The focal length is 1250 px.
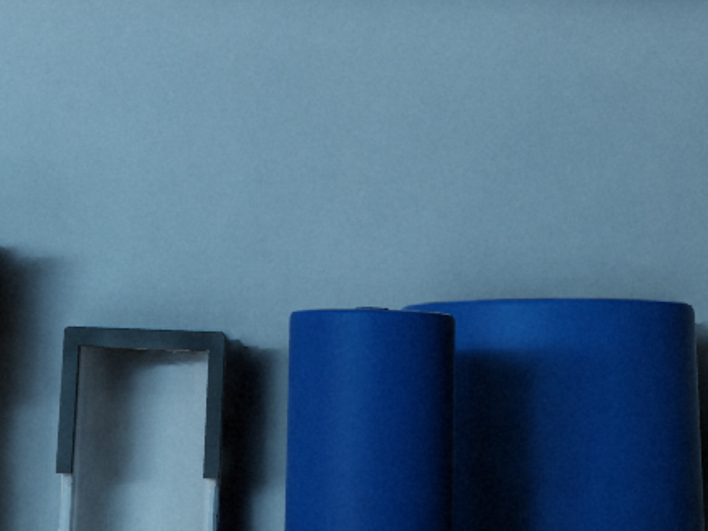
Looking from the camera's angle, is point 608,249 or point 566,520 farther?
point 608,249

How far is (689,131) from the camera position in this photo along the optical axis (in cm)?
16.4

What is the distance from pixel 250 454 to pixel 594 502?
4.7cm

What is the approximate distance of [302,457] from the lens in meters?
0.102

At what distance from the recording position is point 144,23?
0.524 feet

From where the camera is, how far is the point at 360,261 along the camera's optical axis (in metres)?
0.160

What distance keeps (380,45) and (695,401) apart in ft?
0.196

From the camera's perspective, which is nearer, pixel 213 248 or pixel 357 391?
pixel 357 391

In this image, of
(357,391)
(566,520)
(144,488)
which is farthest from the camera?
(144,488)

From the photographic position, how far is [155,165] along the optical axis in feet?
0.520

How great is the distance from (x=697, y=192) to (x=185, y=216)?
0.066 meters

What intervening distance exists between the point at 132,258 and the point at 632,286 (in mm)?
63

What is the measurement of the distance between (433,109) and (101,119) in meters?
0.043

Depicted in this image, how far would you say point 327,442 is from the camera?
0.329 feet

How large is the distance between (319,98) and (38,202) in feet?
0.125

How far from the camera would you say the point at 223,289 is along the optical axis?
0.518ft

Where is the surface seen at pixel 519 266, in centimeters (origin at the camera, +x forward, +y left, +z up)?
(16.1, -2.1, 0.0)

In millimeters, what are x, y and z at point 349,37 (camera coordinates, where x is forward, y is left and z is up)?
(162, 1, 30)

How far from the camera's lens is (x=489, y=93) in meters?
0.163

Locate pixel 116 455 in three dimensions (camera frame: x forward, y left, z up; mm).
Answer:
(154, 29, -23)

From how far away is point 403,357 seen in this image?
0.100m

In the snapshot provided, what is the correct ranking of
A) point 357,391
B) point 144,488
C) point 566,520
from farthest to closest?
point 144,488
point 566,520
point 357,391
